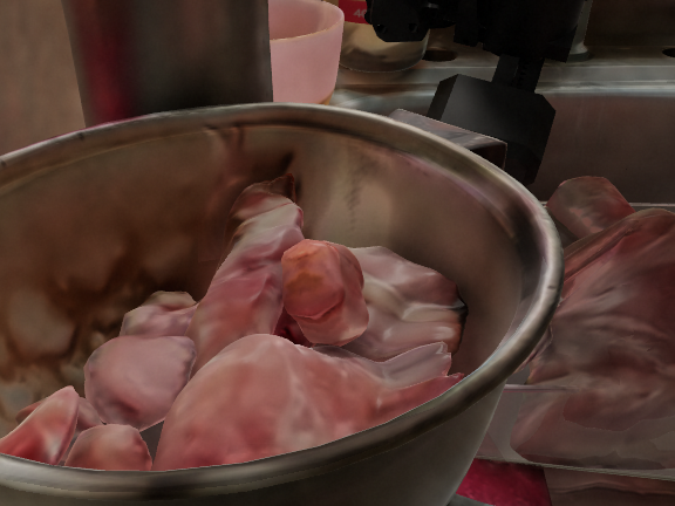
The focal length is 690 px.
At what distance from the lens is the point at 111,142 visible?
239 mm

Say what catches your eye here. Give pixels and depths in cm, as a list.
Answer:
- small pink chicken scrap (308, 279): 18.8 cm
- pink raw chicken (626, 313): 31.6 cm

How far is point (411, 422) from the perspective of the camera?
120 mm

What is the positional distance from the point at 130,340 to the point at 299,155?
9.0 cm

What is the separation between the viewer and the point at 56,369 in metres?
0.235

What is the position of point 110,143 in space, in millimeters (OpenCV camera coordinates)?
(-77, -37, 239)

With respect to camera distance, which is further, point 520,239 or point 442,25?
point 442,25

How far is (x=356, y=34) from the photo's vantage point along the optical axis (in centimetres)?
48.9

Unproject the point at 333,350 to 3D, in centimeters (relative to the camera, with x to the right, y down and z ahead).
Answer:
(-0.1, 2.7, 19.1)

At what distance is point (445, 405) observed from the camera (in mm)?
123

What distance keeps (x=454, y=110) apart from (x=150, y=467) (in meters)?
0.233

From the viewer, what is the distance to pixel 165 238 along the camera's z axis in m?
0.261

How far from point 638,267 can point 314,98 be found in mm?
215

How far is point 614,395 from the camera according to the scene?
31.6 centimetres

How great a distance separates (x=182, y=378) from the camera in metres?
0.184

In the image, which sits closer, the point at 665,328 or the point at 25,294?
the point at 25,294

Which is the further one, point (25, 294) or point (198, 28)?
point (198, 28)

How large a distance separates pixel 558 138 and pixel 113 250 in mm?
382
